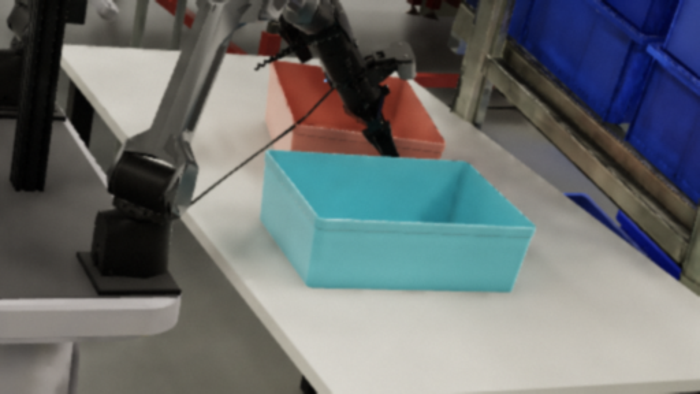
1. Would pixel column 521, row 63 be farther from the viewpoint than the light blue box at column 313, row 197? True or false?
True.
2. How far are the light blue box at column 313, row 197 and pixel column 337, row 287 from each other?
0.23 m.
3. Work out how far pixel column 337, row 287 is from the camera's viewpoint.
1.98 m.
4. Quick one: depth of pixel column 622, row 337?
2.01 m.
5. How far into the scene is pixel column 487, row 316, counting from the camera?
1.99 m.
